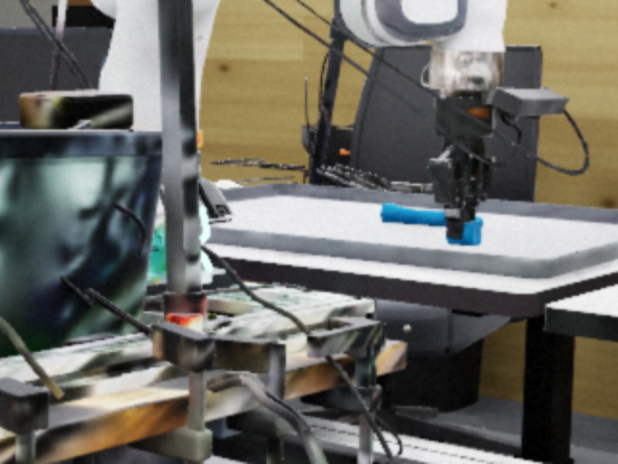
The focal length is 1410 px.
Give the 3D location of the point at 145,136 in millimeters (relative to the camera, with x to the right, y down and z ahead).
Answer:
(-148, -87, 1294)

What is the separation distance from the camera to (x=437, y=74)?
5.575ft

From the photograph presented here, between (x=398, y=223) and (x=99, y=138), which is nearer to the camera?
(x=99, y=138)

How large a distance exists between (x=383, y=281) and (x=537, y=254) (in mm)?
291

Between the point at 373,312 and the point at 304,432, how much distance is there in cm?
32.2

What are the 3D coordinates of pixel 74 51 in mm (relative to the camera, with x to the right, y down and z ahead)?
(-384, -296, 2336)

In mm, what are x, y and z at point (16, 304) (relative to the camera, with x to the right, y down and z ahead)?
(-242, 60, 1181)

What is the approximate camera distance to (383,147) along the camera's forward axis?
3.49 meters

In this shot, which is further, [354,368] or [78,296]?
[354,368]

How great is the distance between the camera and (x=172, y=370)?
1265 millimetres

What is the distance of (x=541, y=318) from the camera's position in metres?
1.91

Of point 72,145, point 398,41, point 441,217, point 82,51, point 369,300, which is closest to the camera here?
point 72,145

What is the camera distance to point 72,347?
1.21 metres

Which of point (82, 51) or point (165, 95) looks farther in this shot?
point (82, 51)

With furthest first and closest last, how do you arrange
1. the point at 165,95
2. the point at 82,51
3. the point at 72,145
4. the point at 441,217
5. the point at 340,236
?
1. the point at 82,51
2. the point at 441,217
3. the point at 340,236
4. the point at 165,95
5. the point at 72,145

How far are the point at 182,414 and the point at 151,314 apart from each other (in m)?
0.21

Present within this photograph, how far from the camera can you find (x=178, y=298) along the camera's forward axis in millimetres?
1281

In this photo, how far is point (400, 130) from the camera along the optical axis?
11.439 ft

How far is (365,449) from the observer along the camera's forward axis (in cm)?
141.3

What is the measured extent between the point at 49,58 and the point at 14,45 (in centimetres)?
9.0

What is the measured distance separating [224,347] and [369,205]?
114.7cm

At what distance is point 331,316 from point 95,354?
340mm

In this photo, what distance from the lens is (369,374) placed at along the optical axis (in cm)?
139.6
